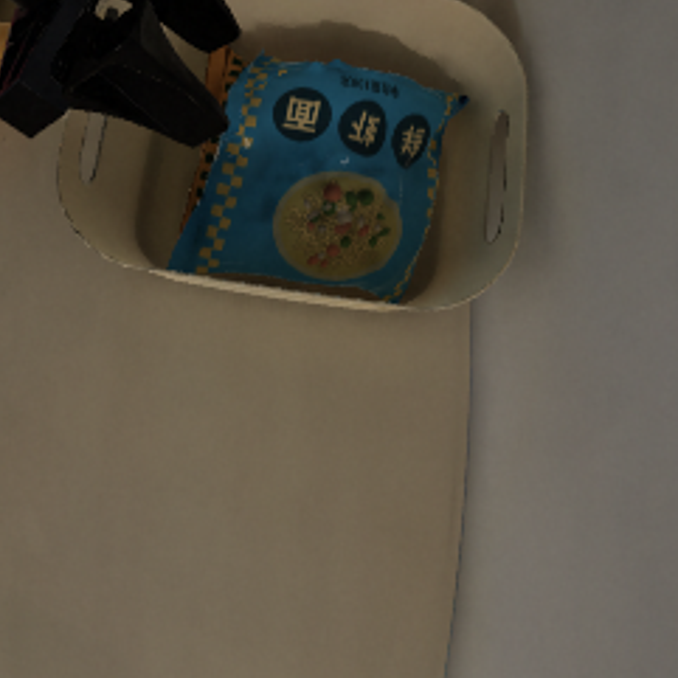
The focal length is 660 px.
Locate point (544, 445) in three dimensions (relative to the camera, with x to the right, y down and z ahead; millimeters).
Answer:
(108, 55, 329)

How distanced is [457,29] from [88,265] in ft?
0.980

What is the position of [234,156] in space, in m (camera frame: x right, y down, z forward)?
(-0.057, -0.103, 0.355)

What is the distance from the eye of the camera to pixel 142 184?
0.442 meters

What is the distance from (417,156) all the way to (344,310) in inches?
4.99

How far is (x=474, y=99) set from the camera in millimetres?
393

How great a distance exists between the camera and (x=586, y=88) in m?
0.274

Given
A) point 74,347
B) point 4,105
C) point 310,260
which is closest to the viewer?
point 4,105

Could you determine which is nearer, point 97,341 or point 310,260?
point 310,260

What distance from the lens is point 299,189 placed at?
356 millimetres

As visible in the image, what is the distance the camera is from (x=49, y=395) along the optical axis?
0.439 meters

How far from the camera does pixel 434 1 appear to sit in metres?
0.333

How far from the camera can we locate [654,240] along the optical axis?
227 mm

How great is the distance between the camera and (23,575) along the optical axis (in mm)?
431

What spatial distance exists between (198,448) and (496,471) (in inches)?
8.00

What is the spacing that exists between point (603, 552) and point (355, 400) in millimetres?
234
